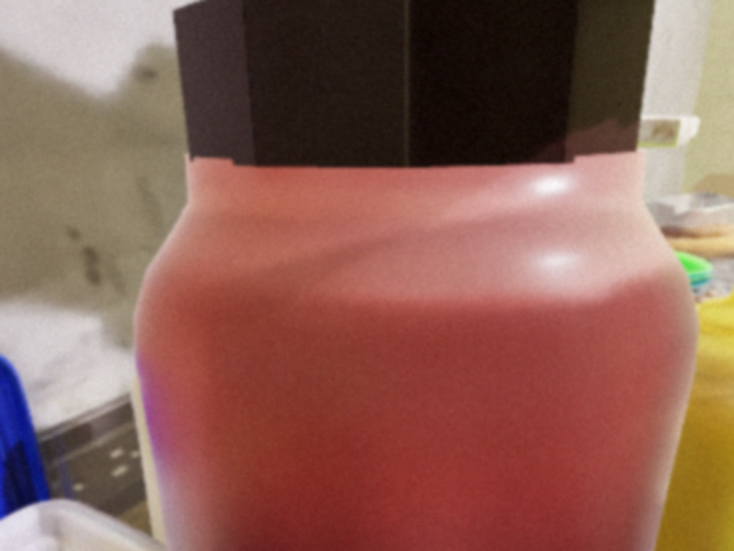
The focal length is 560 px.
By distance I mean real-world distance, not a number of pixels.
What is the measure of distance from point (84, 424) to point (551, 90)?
0.36 meters

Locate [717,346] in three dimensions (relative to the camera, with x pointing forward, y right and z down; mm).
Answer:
(221, 142, 29)

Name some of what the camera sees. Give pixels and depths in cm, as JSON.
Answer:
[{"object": "red ketchup bottle", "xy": [417, 406], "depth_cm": 4.2}]

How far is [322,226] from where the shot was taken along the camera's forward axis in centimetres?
4.7

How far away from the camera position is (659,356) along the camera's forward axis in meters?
0.05

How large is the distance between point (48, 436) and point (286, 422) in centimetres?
33.3

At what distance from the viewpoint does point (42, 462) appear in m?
0.31

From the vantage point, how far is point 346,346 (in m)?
0.04

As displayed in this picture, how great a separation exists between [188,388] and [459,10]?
38mm

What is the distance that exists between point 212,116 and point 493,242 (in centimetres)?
2.8

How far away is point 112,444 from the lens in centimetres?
34.8

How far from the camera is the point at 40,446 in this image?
0.31 meters

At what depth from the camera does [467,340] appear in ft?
0.14

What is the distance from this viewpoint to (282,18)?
4.4 centimetres

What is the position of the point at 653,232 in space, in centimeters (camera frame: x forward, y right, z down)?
(5.5, 2.8, -0.4)
